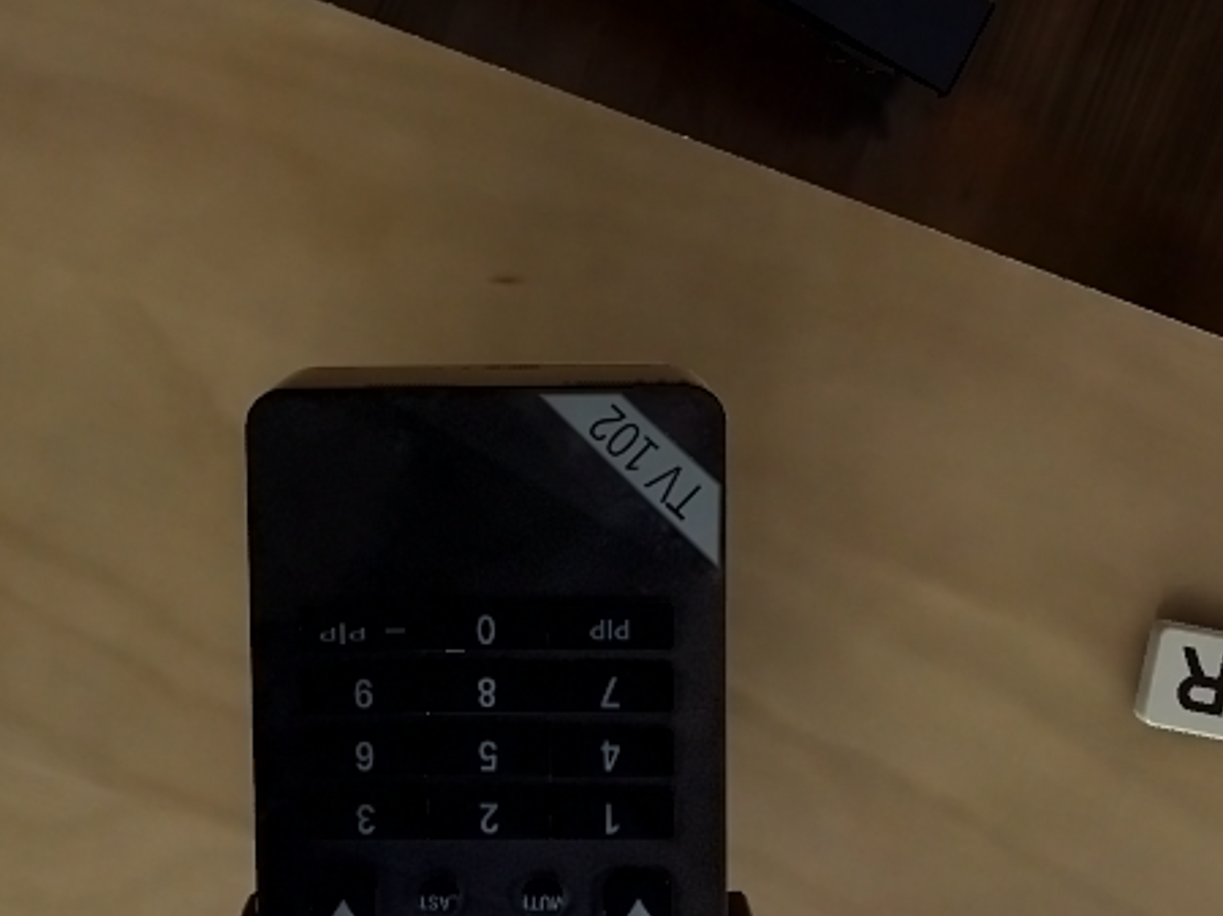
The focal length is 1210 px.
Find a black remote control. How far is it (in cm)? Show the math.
Pixel: (474, 822)
Edges: (252, 764), (727, 760)
Apparent size = √((727 − 252)² + (764 − 760)²) = 475 px
Actual size ≈ 5.4 cm
Depth = focal length × actual size / apparent size = 1210 × 5.4 / 475 = 13.8 cm
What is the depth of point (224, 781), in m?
0.22
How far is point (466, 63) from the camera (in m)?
0.22
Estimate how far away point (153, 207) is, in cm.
21.6
